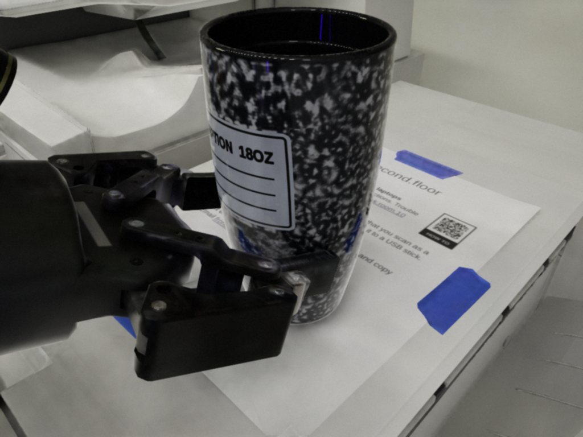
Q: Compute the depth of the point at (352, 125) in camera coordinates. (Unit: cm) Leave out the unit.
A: 20.3
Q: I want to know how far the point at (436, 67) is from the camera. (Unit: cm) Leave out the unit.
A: 79.6
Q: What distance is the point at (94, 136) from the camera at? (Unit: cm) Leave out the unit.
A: 38.2
